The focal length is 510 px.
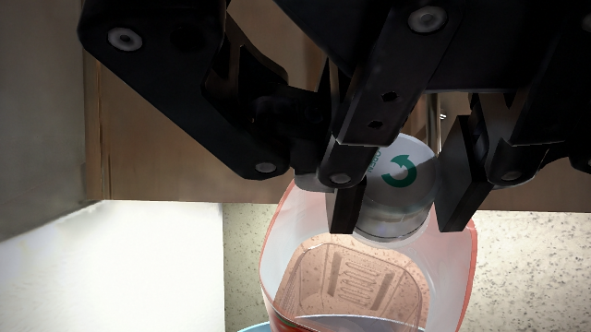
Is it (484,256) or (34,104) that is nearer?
(34,104)

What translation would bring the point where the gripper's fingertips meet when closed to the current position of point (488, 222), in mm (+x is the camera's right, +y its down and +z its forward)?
(243, 68, 558)

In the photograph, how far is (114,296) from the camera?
29.78 inches

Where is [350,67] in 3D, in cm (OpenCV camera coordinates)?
(1.0, -1.8, 9.4)

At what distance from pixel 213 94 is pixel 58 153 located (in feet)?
2.15

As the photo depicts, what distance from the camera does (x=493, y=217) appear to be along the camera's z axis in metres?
0.72

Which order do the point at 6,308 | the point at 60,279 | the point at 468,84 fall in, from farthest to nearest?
1. the point at 60,279
2. the point at 6,308
3. the point at 468,84

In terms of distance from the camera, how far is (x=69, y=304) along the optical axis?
0.69 metres

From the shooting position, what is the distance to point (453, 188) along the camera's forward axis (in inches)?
5.81

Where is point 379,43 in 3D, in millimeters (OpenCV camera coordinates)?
(13, -19, 78)

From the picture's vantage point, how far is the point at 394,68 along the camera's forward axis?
82mm

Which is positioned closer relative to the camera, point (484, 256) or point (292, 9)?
point (292, 9)

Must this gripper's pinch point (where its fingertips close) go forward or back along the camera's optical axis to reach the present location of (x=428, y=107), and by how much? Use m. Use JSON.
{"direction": "forward", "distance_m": 0.264}

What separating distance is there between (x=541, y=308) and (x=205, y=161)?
0.49 m

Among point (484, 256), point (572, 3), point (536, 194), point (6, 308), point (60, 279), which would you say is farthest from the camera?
point (484, 256)

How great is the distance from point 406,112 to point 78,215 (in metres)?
0.69

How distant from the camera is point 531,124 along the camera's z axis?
9.8cm

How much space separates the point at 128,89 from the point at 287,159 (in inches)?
23.66

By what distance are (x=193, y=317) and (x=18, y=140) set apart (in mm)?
437

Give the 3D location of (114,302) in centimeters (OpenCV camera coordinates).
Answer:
(-26.8, 20.4, 75.8)

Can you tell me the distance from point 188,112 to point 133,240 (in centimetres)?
73.7

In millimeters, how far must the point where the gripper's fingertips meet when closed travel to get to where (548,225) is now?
607

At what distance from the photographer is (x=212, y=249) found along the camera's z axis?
0.95 m

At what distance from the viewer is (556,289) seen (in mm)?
686

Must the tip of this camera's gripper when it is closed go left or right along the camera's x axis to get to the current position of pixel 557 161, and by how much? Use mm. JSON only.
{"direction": "right", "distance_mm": 183}

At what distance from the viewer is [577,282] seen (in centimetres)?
67.3

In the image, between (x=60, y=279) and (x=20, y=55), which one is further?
(x=60, y=279)
